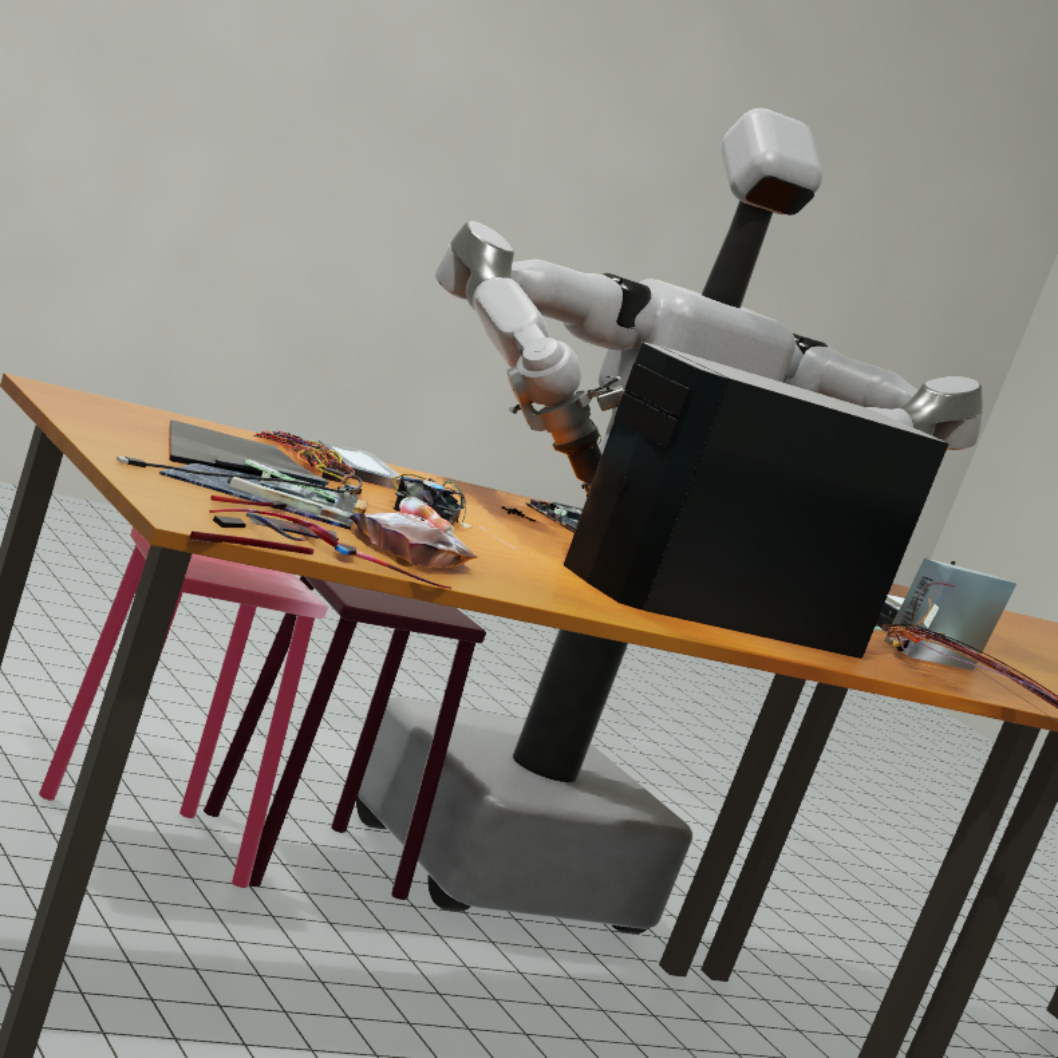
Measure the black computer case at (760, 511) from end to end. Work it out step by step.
Physical size ~ 47.9 cm
Opposite edges: (601, 456), (901, 560)
Apparent size = sqrt((901 - 601)**2 + (560 - 456)**2) = 318 px
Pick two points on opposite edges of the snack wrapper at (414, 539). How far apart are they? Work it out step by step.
Physical size ~ 14.8 cm
Opposite edges: (361, 513), (462, 563)
Apparent size = sqrt((462 - 361)**2 + (563 - 513)**2) = 113 px
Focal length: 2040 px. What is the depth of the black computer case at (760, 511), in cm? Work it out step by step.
Distance from the camera = focal length * physical size / apparent size = 2040 * 47.9 / 318 = 307.3 cm
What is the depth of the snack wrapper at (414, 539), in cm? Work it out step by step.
Distance from the camera = focal length * physical size / apparent size = 2040 * 14.8 / 113 = 267.2 cm
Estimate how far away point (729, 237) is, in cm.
355.9
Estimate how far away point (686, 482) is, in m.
2.78
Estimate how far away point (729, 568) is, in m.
2.87
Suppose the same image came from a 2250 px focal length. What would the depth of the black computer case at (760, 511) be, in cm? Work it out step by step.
Distance from the camera = focal length * physical size / apparent size = 2250 * 47.9 / 318 = 338.9 cm
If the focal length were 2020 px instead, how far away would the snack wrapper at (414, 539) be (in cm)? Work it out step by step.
Distance from the camera = focal length * physical size / apparent size = 2020 * 14.8 / 113 = 264.6 cm
